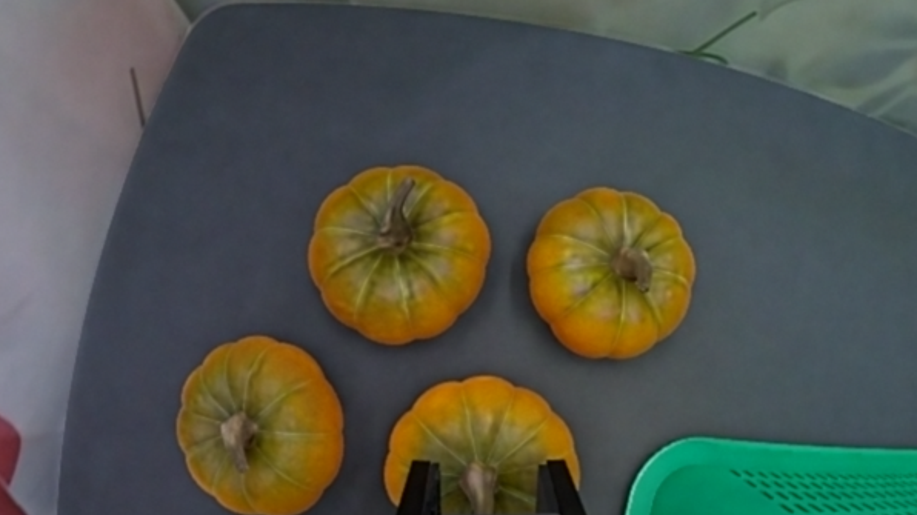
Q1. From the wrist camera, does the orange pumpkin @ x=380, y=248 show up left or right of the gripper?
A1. Left.

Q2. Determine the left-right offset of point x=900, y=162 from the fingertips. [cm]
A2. 30.9 centimeters right.

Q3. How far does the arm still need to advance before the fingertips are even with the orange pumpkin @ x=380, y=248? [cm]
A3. 5.3 centimeters.

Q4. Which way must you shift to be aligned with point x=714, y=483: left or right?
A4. Right.

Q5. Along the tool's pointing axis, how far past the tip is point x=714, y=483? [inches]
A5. 1.2 inches.

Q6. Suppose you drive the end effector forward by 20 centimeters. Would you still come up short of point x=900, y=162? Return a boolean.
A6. False

